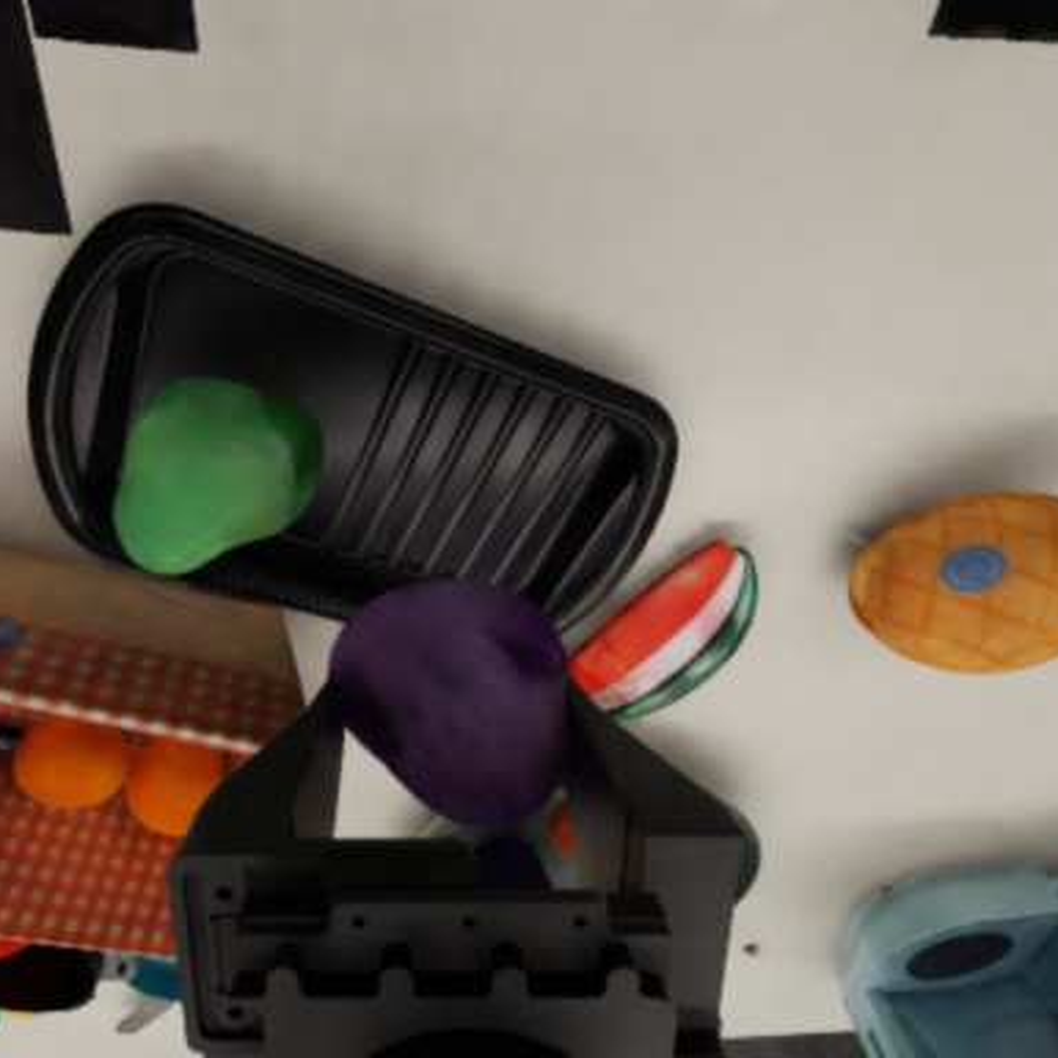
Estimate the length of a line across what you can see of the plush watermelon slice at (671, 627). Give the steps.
Physical span ≈ 5.4 cm
Opposite edges: (642, 590), (710, 676)
Apparent span = √((710 - 642)² + (676 - 590)²) = 110 px
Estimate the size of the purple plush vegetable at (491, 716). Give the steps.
Physical span ≈ 7.2 cm
Opposite edges: (370, 600), (558, 779)
Apparent span = √((558 - 370)² + (779 - 600)²) = 260 px
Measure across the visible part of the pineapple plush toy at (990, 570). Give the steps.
Physical span ≈ 8.0 cm
Opposite edges: (980, 493), (1005, 672)
Apparent span = √((1005 - 980)² + (672 - 493)²) = 181 px
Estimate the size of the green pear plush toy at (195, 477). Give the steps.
Physical span ≈ 6.5 cm
Opposite edges: (124, 459), (305, 505)
Apparent span = √((305 - 124)² + (505 - 459)²) = 187 px
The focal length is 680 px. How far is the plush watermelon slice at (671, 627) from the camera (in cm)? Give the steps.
Distance = focal length × physical span / apparent span = 680 × 5.4 / 110 = 33.4 cm
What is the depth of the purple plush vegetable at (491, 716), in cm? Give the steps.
Distance = focal length × physical span / apparent span = 680 × 7.2 / 260 = 18.8 cm
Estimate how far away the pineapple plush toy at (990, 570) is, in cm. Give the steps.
Distance = focal length × physical span / apparent span = 680 × 8.0 / 181 = 30.1 cm
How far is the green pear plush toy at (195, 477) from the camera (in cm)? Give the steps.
Distance = focal length × physical span / apparent span = 680 × 6.5 / 187 = 23.6 cm
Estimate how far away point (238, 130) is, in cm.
23.3
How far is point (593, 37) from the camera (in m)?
0.224
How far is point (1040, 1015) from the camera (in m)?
0.556
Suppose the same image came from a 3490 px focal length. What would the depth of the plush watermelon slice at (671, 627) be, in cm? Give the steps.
Distance = focal length × physical span / apparent span = 3490 × 5.4 / 110 = 171.3 cm
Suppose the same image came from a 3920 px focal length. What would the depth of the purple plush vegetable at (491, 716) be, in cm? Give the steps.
Distance = focal length × physical span / apparent span = 3920 × 7.2 / 260 = 108.6 cm
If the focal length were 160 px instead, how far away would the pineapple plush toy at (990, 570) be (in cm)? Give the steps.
Distance = focal length × physical span / apparent span = 160 × 8.0 / 181 = 7.1 cm
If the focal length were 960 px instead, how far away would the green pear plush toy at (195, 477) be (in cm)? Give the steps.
Distance = focal length × physical span / apparent span = 960 × 6.5 / 187 = 33.4 cm
